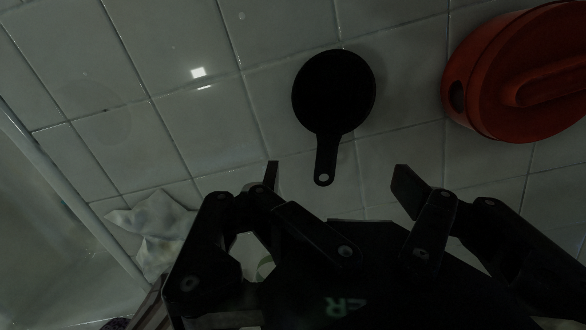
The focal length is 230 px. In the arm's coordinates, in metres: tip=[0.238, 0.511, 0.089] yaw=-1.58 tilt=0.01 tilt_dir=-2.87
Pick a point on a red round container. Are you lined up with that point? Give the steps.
Red round container: at (525, 74)
Spot straight below the gripper: (323, 141)
Offset right in the image ~ 0.169 m
Offset up in the image ~ 0.066 m
Image right, in the arm's axes = (cos(yaw), sin(yaw)) = (cos(-1.58), sin(-1.58)) = (-0.009, -1.000)
Image up, in the arm's axes = (-sin(yaw), cos(yaw)) = (1.000, -0.009)
Move = offset right * image right + offset up * image up = 0.169 * (-0.009, -1.000) + 0.066 * (1.000, -0.009) = (0.064, -0.170) m
New position = tip + move = (0.238, 0.511) + (0.064, -0.170) = (0.302, 0.341) m
Length of the move = sqrt(0.064**2 + (-0.170)**2) = 0.182 m
Lined up (within 0.02 m)? 0.182 >= 0.02, so no
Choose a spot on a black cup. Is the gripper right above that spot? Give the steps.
Black cup: at (339, 85)
Spot straight below the gripper: (323, 141)
Offset right in the image ~ 0.021 m
Offset up in the image ~ 0.045 m
Image right, in the arm's axes = (cos(yaw), sin(yaw)) = (cos(-1.58), sin(-1.58)) = (-0.009, -1.000)
Image up, in the arm's axes = (-sin(yaw), cos(yaw)) = (1.000, -0.009)
Move = offset right * image right + offset up * image up = 0.021 * (-0.009, -1.000) + 0.045 * (1.000, -0.009) = (0.045, -0.021) m
New position = tip + move = (0.238, 0.511) + (0.045, -0.021) = (0.283, 0.490) m
Length of the move = sqrt(0.045**2 + (-0.021)**2) = 0.050 m
Lined up (within 0.02 m)? 0.050 >= 0.02, so no
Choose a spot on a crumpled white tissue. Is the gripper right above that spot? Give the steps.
Crumpled white tissue: at (168, 219)
Spot straight below the gripper: (323, 141)
Offset right in the image ~ -0.209 m
Offset up in the image ~ -0.144 m
Image right, in the arm's axes = (cos(yaw), sin(yaw)) = (cos(-1.58), sin(-1.58)) = (-0.009, -1.000)
Image up, in the arm's axes = (-sin(yaw), cos(yaw)) = (1.000, -0.009)
Move = offset right * image right + offset up * image up = -0.209 * (-0.009, -1.000) + (-0.144) * (1.000, -0.009) = (-0.142, 0.210) m
New position = tip + move = (0.238, 0.511) + (-0.142, 0.210) = (0.096, 0.721) m
Length of the move = sqrt((-0.142)**2 + 0.210**2) = 0.254 m
Lined up (within 0.02 m)? 0.254 >= 0.02, so no
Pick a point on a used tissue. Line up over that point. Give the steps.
Used tissue: at (158, 250)
Spot straight below the gripper: (323, 141)
Offset right in the image ~ -0.228 m
Offset up in the image ~ -0.193 m
Image right, in the arm's axes = (cos(yaw), sin(yaw)) = (cos(-1.58), sin(-1.58)) = (-0.009, -1.000)
Image up, in the arm's axes = (-sin(yaw), cos(yaw)) = (1.000, -0.009)
Move = offset right * image right + offset up * image up = -0.228 * (-0.009, -1.000) + (-0.193) * (1.000, -0.009) = (-0.191, 0.230) m
New position = tip + move = (0.238, 0.511) + (-0.191, 0.230) = (0.047, 0.741) m
Length of the move = sqrt((-0.191)**2 + 0.230**2) = 0.299 m
Already lined up (within 0.02 m)? 0.299 >= 0.02, so no
